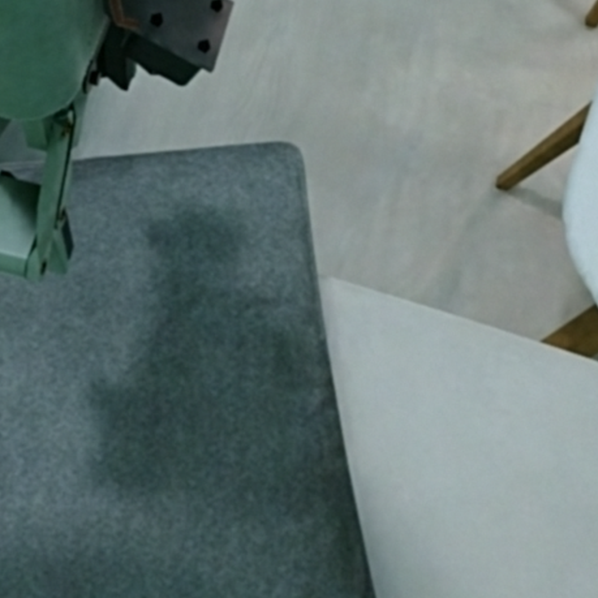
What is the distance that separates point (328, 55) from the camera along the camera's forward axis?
1191 mm

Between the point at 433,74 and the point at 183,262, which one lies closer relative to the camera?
the point at 183,262

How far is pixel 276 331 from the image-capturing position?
0.451m

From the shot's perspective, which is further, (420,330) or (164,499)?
(420,330)

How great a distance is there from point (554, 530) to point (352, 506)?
14.2cm

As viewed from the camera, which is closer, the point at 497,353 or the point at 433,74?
the point at 497,353

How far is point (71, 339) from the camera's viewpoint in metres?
0.419

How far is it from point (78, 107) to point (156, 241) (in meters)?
0.191

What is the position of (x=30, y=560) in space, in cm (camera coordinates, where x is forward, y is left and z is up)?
(38.2, 12.1, -11.8)

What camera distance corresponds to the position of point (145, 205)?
0.467 metres

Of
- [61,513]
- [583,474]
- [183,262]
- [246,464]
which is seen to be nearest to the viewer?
[61,513]

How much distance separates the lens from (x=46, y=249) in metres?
0.269

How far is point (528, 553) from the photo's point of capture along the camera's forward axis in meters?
0.502

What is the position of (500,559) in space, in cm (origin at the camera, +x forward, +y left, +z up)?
(49.8, -11.3, -14.7)

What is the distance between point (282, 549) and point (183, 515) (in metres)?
0.050

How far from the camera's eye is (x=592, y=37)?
1.282 m

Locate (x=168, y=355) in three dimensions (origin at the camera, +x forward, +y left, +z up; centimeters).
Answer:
(42.8, 6.5, -2.8)

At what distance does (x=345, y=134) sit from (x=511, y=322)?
32.1 centimetres

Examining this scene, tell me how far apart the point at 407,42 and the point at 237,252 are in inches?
33.35

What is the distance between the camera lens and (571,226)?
65.0cm

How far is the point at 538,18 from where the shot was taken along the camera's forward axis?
1.279 metres

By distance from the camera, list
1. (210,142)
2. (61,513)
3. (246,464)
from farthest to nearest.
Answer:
(210,142), (246,464), (61,513)

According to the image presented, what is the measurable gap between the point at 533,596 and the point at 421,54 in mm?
885
